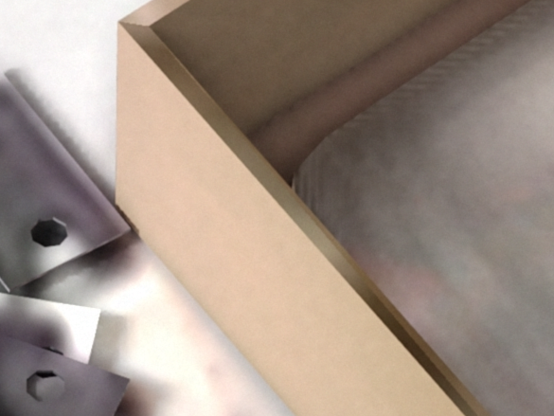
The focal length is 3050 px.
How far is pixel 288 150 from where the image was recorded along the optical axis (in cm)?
47.8

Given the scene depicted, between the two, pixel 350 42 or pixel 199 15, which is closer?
pixel 199 15

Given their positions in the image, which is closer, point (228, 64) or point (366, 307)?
point (366, 307)

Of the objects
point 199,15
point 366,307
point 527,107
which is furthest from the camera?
point 527,107

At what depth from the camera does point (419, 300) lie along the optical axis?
0.454m

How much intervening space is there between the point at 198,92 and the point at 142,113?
16mm

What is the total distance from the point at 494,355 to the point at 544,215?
2.6 cm

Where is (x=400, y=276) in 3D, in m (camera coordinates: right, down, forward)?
(0.018, 0.010, 0.457)

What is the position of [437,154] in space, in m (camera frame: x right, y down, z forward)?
(0.025, -0.008, 0.470)

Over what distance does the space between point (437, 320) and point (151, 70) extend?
0.057m

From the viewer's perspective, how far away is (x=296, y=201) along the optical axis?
1.389ft

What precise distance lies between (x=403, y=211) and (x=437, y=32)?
4.4cm

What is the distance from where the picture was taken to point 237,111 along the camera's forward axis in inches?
18.61

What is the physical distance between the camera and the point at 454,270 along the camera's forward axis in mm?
457

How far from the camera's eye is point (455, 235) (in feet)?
1.509

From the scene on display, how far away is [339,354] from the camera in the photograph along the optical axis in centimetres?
42.8

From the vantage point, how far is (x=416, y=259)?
45.8 cm

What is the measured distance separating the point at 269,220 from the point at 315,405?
0.031m

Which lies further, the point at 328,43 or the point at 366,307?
the point at 328,43

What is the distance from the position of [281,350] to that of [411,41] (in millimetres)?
72

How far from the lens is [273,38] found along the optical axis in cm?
46.7

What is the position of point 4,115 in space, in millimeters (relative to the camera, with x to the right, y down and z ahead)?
(-43, -15, 479)

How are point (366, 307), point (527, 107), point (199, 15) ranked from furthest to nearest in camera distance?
point (527, 107)
point (199, 15)
point (366, 307)
